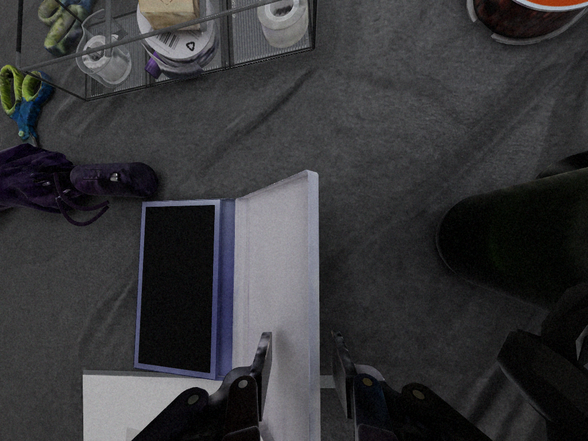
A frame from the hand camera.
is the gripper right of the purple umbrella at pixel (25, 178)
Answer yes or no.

Yes.

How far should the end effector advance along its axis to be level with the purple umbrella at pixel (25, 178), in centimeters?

5.6 centimeters.

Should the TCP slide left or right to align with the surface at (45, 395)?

Left.

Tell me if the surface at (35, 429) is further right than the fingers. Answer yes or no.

No.

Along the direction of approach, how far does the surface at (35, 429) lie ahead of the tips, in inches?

4.4 inches.

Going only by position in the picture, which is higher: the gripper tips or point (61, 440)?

The gripper tips.

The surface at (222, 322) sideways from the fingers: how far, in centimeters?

Left: 8.5 centimeters.

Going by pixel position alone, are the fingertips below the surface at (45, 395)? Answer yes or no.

No.

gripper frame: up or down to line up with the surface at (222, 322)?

Down.

